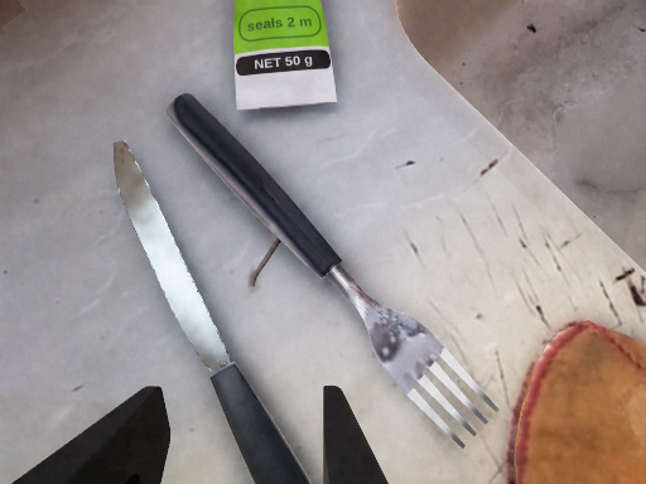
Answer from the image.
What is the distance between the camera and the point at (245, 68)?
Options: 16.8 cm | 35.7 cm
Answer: 16.8 cm
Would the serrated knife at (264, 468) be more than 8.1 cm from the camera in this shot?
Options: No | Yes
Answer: Yes
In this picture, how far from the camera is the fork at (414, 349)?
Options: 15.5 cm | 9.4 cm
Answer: 15.5 cm
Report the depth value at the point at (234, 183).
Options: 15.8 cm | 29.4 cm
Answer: 15.8 cm
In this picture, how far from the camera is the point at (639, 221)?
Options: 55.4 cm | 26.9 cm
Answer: 26.9 cm
